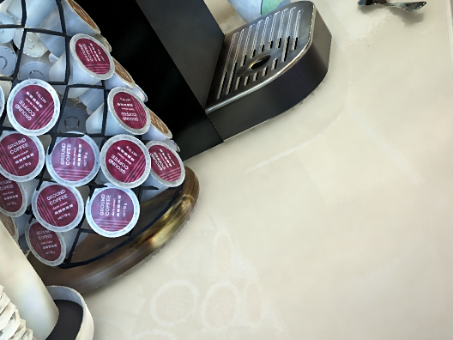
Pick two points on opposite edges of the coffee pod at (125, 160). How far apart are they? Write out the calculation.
Actual size ≈ 5.0 cm
Edges: (120, 187), (130, 135)
Size in the image = √((130 − 120)² + (187 − 135)²) = 53 px
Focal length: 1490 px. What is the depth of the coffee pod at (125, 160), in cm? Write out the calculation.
Depth = focal length × actual size / size in the image = 1490 × 5.0 / 53 = 140.6 cm
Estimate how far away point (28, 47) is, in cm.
144.8
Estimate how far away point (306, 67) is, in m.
1.51
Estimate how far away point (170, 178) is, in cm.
140.1
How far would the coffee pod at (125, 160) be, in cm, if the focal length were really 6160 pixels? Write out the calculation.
Depth = focal length × actual size / size in the image = 6160 × 5.0 / 53 = 581.1 cm
